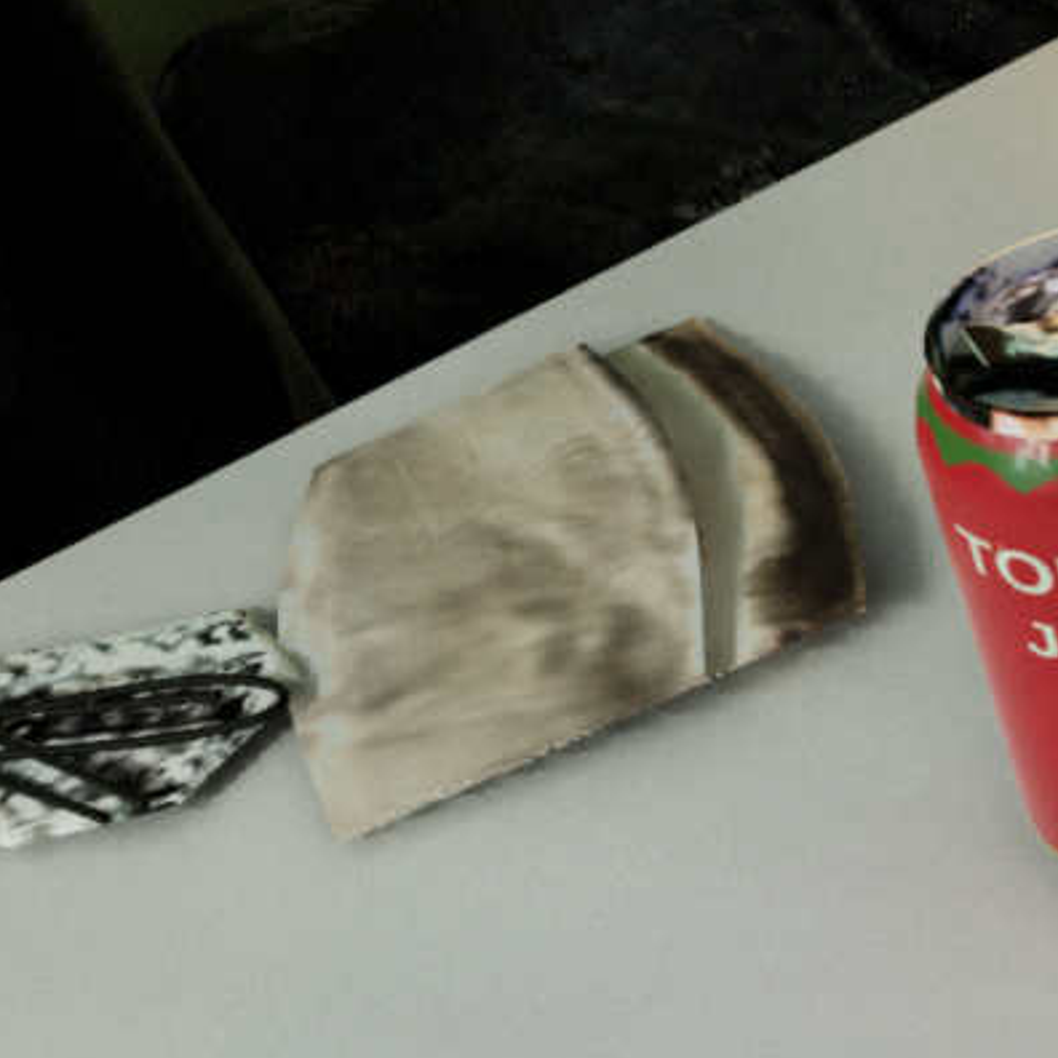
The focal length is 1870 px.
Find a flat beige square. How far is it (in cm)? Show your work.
Location: (663, 450)
Opposite edges: (301, 663), (822, 433)
Size in the image = √((822 - 301)² + (663 - 433)²) = 570 px
Actual size ≈ 15.2 cm
Distance from the camera = focal length · actual size / size in the image = 1870 · 15.2 / 570 = 49.9 cm
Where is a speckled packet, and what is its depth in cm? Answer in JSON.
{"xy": [169, 695], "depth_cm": 49.4}
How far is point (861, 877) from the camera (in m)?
0.396
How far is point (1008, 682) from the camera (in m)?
0.343
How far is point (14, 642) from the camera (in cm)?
55.2
